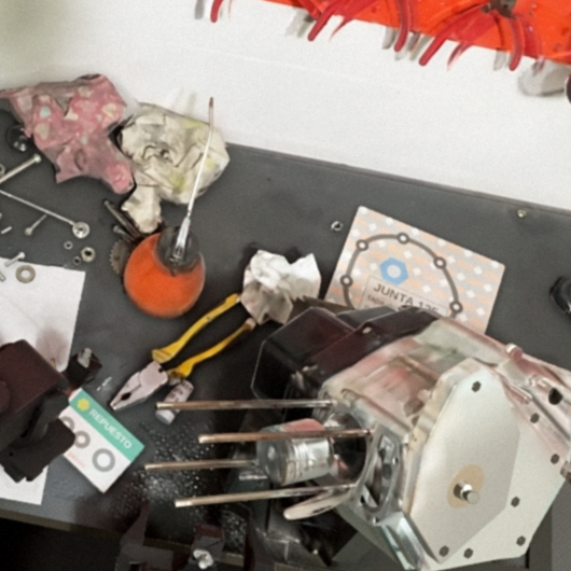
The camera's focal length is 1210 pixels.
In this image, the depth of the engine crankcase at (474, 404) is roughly 1.00 m.
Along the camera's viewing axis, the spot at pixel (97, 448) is 1.31 m out.
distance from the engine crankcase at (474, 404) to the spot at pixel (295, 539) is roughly 0.38 m
